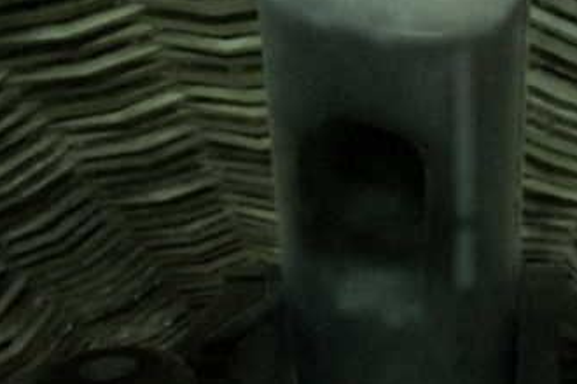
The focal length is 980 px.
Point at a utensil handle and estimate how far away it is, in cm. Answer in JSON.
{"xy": [364, 23], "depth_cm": 6.5}
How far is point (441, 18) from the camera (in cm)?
6.5
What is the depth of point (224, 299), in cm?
9.9
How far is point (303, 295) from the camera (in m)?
0.09
